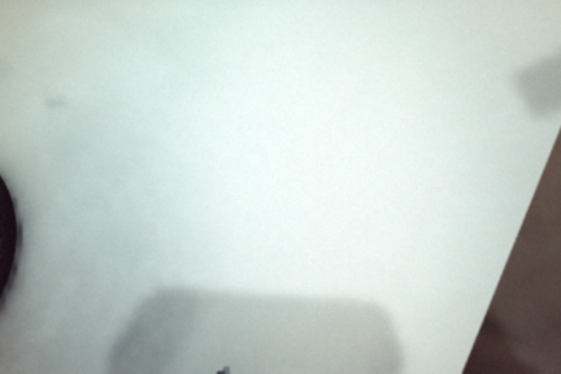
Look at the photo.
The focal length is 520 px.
How far in the gripper's pointing direction does point 142,113 lie beyond the fingertips? Reply in plain English. 95 mm.
Please say if point 117,311 is on the left or right of the tool. Reply in plain English. Should be left.
To center point 142,113 on the gripper's axis, what sideways and vertical motion is required? Reply in plain English. Roughly 56 mm to the left and 32 mm up.
how far should the hand go to the side and up or down to be in front of point 326,204
Reply in plain English. About 8 mm to the right and 8 mm up.
What's the approach-axis offset to point 326,204 from the fingertips? Reply in plain English. Close to 73 mm.
